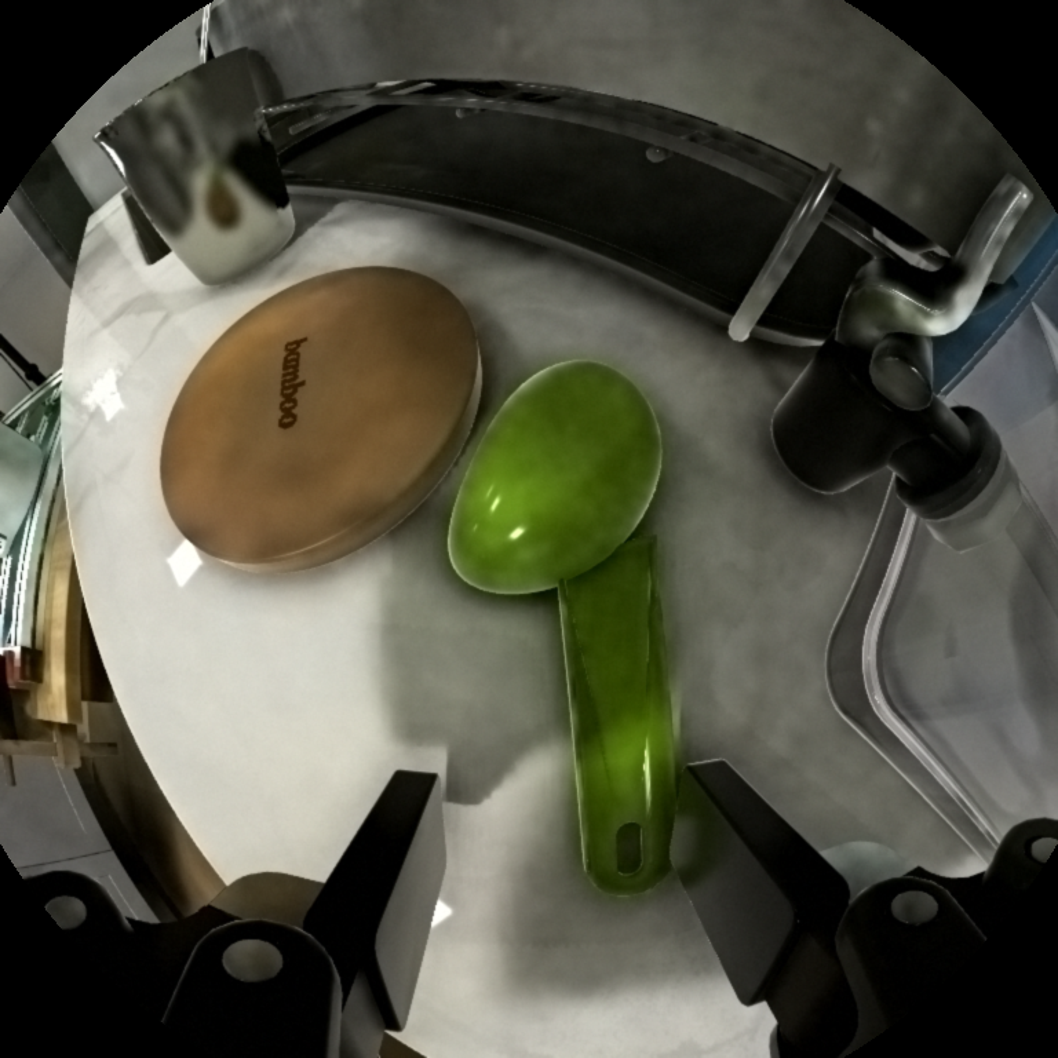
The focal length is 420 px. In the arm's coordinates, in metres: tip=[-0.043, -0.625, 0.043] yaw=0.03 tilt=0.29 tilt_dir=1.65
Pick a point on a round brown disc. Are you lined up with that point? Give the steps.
Round brown disc: pixel (327, 356)
Where the gripper would land: (558, 799)
Error right in the picture ≈ -0.058 m
Error up in the picture ≈ 0.101 m
Picture right, in the arm's axes = (cos(yaw), sin(yaw)) = (cos(0.03), sin(0.03)) = (1.000, 0.030)
Picture up, in the arm's axes = (-sin(yaw), cos(yaw)) = (-0.030, 1.000)
Move = error right * picture right + error up * picture up = -0.058 * (1.000, 0.030) + 0.101 * (-0.030, 1.000) = (-0.061, 0.099) m
Target = tip + move = (-0.043, -0.625) + (-0.061, 0.099) = (-0.104, -0.526) m
Length of the move = sqrt((-0.061)^2 + 0.099^2) = 0.116 m
Lined up (within 0.02 m)? 0.116 >= 0.02, so no
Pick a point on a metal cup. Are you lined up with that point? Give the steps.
Metal cup: pixel (215, 214)
Where the gripper would land: (558, 799)
Error right in the picture ≈ -0.125 m
Error up in the picture ≈ 0.173 m
Picture right, in the arm's axes = (cos(yaw), sin(yaw)) = (cos(0.03), sin(0.03)) = (1.000, 0.030)
Picture up, in the arm's axes = (-sin(yaw), cos(yaw)) = (-0.030, 1.000)
Move = error right * picture right + error up * picture up = -0.125 * (1.000, 0.030) + 0.173 * (-0.030, 1.000) = (-0.130, 0.169) m
Target = tip + move = (-0.043, -0.625) + (-0.130, 0.169) = (-0.173, -0.456) m
Length of the move = sqrt((-0.130)^2 + 0.169^2) = 0.213 m
Lined up (within 0.02 m)? 0.213 >= 0.02, so no
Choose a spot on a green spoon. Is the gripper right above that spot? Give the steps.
Green spoon: pixel (590, 437)
Where the gripper would land: (558, 799)
Error right in the picture ≈ 0.006 m
Error up in the picture ≈ 0.067 m
Picture right, in the arm's axes = (cos(yaw), sin(yaw)) = (cos(0.03), sin(0.03)) = (1.000, 0.030)
Picture up, in the arm's axes = (-sin(yaw), cos(yaw)) = (-0.030, 1.000)
Move = error right * picture right + error up * picture up = 0.006 * (1.000, 0.030) + 0.067 * (-0.030, 1.000) = (0.004, 0.067) m
Target = tip + move = (-0.043, -0.625) + (0.004, 0.067) = (-0.039, -0.558) m
Length of the move = sqrt(0.004^2 + 0.067^2) = 0.067 m
Lined up (within 0.02 m)? 0.067 >= 0.02, so no
